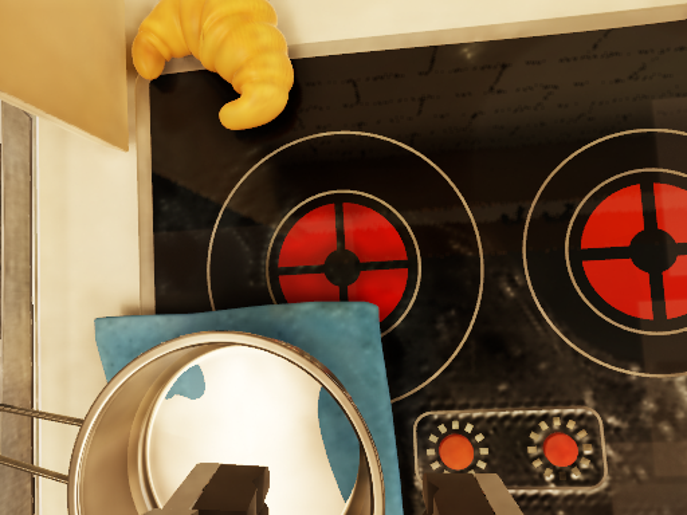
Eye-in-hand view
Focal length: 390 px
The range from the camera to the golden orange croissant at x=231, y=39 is 5.4 in.
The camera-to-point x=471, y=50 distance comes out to 5.9 in.
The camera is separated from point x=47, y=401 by 6.4 in.
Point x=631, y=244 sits 5.6 in from the camera.
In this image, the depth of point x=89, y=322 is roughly 6.4 in.
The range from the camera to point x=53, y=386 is 6.4 in.
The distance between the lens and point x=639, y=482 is 5.4 in.
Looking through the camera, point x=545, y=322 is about 5.6 in away.
